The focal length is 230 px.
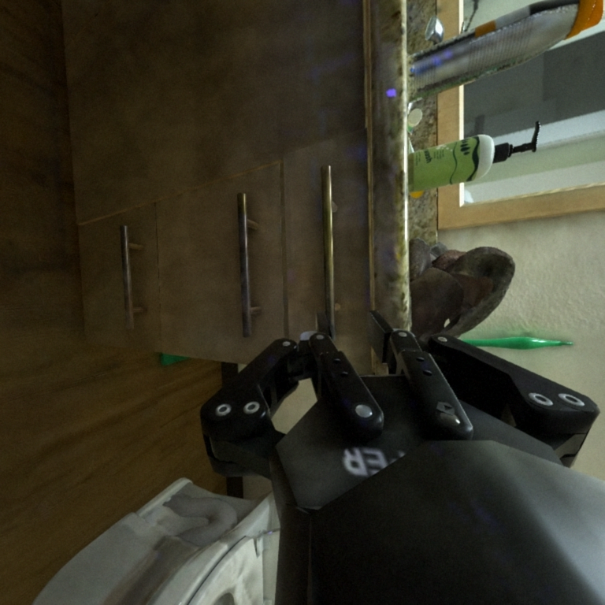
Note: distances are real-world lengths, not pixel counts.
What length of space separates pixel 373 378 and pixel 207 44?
0.548m

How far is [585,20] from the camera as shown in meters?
0.249

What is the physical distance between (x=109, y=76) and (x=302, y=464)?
77.9 cm

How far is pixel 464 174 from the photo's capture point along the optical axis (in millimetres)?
381

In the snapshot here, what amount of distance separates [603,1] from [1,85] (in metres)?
1.050

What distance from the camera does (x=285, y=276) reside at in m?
0.332

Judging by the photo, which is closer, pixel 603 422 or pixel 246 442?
pixel 246 442

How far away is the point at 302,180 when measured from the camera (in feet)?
0.994

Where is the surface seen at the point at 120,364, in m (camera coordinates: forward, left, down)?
(0.720, 0.577, 0.196)

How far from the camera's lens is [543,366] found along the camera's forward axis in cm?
61.2

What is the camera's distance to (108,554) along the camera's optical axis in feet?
2.038

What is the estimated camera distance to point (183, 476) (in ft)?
3.005

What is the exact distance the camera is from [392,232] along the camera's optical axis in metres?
0.230

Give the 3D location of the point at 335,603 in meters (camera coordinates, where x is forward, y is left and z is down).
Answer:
(0.032, -0.005, 0.043)

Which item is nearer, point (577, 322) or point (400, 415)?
point (400, 415)

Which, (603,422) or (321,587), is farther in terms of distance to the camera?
(603,422)

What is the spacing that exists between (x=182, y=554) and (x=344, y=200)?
91.1cm
